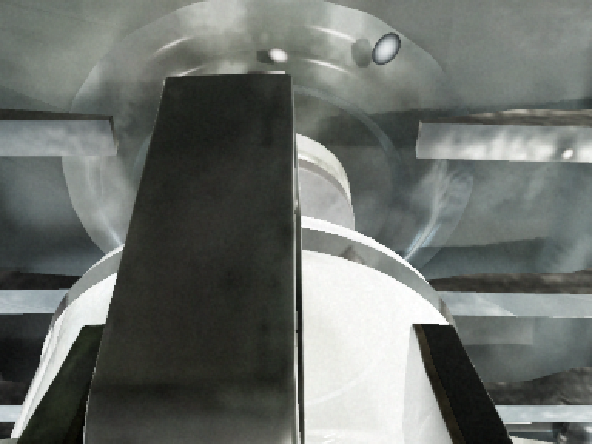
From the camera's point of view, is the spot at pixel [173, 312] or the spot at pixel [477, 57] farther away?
spot at pixel [477, 57]
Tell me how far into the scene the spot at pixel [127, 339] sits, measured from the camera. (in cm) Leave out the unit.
8.7
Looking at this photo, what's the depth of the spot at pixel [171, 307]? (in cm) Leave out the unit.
9.1
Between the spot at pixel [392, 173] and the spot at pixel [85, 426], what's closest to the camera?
spot at pixel [85, 426]
